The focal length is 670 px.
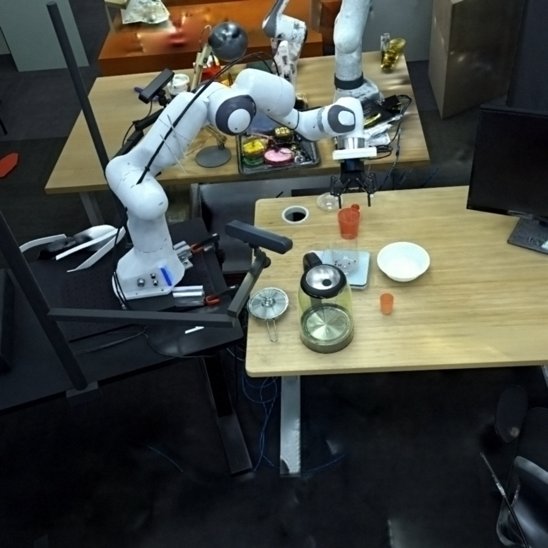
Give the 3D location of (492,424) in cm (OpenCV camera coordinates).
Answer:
(81.9, 56.2, 249.8)

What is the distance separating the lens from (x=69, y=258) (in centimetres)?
225.1

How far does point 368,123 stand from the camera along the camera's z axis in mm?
2689

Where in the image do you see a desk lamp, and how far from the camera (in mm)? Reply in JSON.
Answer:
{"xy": [222, 40], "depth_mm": 2423}

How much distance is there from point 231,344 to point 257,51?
2345mm

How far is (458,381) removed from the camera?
2.643 m

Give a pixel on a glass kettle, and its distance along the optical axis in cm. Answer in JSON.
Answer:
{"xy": [327, 294], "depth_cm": 173.0}

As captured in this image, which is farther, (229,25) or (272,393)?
(272,393)

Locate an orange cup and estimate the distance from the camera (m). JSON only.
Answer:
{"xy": [350, 216], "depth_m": 2.197}

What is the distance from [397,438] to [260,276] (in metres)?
0.878

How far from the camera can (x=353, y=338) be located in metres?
1.902

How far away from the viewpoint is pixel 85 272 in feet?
7.210

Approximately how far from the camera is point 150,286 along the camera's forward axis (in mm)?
2012

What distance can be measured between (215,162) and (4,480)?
58.04 inches

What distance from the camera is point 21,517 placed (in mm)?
2421

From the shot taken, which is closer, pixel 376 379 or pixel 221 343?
pixel 221 343

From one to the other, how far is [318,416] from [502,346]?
3.144 feet

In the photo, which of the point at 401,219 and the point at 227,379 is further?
the point at 227,379

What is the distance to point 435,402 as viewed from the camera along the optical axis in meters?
2.586

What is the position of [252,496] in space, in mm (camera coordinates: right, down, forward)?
(-78, 797, 2391)
